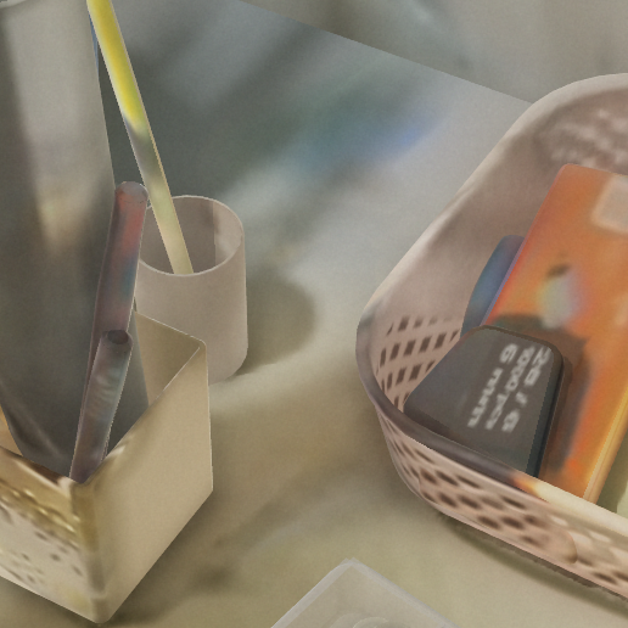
In this picture, how far from the camera is the pen cup at [12, 526]? Roughly is fine. Answer in a sentence.
Answer:
The pen cup at [12, 526] lies at roughly 0.67 m from the camera.
Give me the range from the camera to the thin yellow brush at [124, 78]. Roughly is fine. Answer in a sentence.
Answer:
The picture puts the thin yellow brush at [124, 78] at a depth of 0.68 m.
i need the depth for the spot at [104, 443]
Roughly is fine. Answer in a sentence.
Answer:
Along the camera's viewing axis, the spot at [104, 443] is 0.64 m out.
